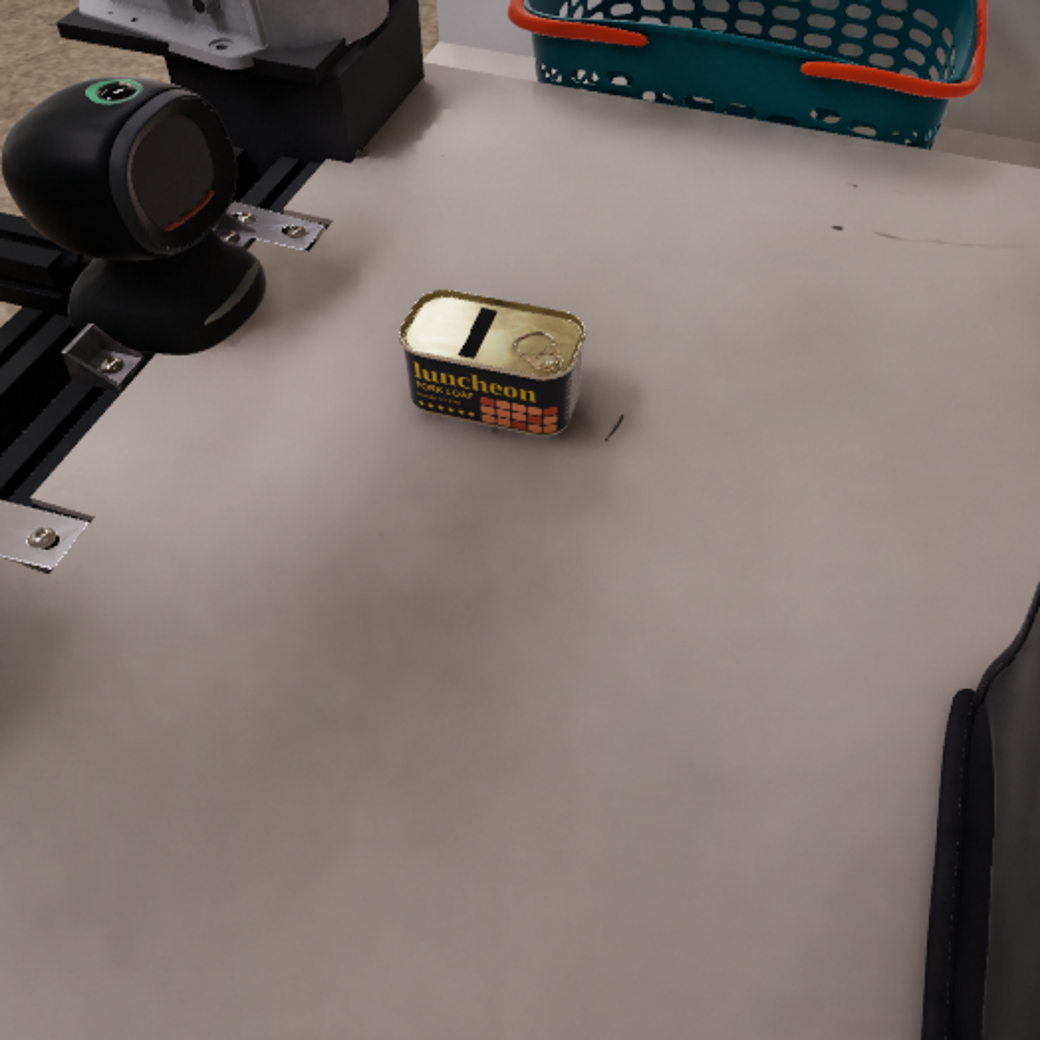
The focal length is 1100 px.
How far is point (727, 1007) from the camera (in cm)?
41.0
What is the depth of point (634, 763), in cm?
47.8
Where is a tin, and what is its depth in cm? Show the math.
Pixel: (455, 360)
Edge pixels: (401, 344), (581, 379)
Size in the image = √((581 − 401)² + (379 − 344)²) = 183 px
True size ≈ 10.1 cm
Depth = focal length × true size ÷ size in the image = 1100 × 10.1 ÷ 183 = 60.7 cm
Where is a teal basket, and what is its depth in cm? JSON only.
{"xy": [786, 90], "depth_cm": 84.6}
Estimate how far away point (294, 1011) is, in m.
0.405
